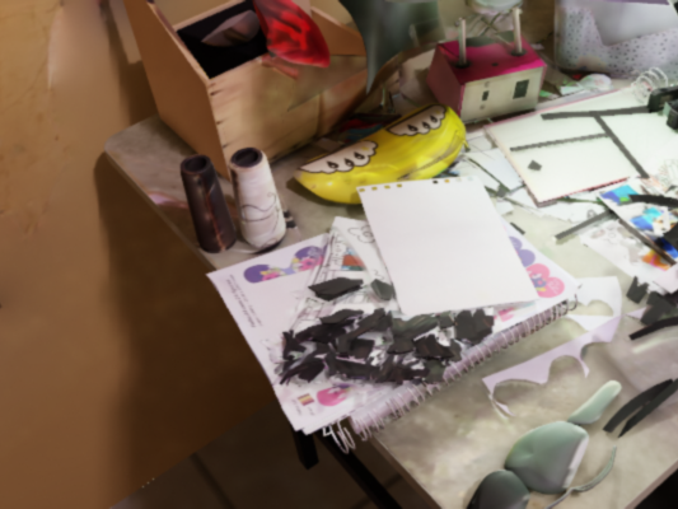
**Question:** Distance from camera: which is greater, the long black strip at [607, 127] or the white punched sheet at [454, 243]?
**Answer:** The long black strip

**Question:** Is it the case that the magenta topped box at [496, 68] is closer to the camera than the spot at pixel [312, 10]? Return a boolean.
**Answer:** True

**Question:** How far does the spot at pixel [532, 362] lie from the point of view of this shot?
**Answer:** Approximately 75.0 cm

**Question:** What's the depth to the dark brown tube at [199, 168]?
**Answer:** Approximately 86.0 cm

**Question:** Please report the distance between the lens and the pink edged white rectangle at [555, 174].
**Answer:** Approximately 92.4 cm

